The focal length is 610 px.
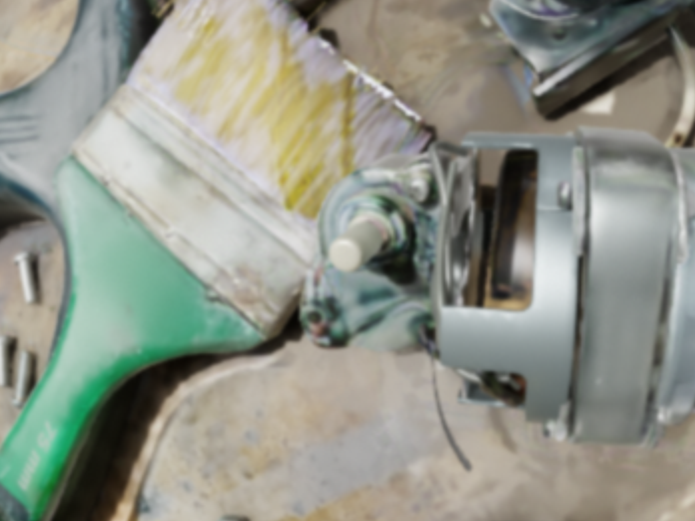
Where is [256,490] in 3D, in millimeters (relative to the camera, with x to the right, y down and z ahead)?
(-36, 82, 209)

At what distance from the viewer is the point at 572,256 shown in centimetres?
11.5

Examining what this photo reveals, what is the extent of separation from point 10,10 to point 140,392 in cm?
21.9

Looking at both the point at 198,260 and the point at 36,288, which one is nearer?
the point at 198,260

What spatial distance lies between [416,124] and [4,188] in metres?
0.162

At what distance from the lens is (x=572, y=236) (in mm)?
116

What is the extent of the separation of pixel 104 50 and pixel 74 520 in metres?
0.181

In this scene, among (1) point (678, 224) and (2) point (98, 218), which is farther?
(2) point (98, 218)

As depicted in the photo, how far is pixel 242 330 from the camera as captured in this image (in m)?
0.197

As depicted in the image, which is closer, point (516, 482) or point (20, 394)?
point (516, 482)

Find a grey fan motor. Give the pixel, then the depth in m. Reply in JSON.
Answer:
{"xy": [640, 242], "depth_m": 0.108}

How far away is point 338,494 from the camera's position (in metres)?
0.201

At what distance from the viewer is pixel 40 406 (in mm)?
188

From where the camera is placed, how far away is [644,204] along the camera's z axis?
0.352 feet

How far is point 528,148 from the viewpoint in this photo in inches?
5.32

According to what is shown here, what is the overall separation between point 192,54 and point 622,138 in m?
0.147

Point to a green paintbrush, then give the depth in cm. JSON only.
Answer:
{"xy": [150, 232], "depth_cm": 19.6}

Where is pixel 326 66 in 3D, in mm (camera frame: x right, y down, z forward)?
(-9, -64, 198)

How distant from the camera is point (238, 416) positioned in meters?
0.215
